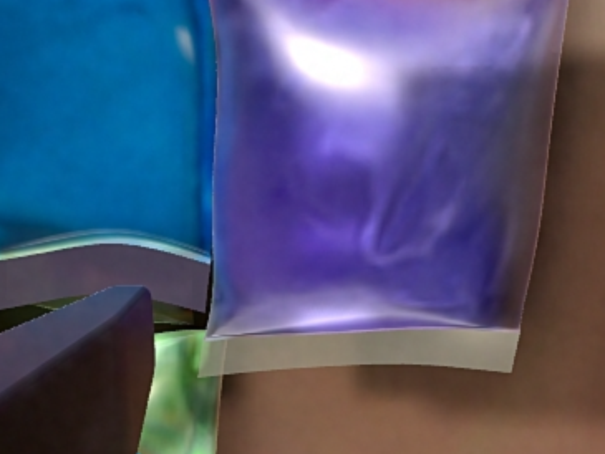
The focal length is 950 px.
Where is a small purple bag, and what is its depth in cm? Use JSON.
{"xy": [456, 60], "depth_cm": 13.9}
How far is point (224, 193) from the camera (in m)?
0.143
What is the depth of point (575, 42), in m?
0.154
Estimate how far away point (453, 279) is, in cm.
15.2
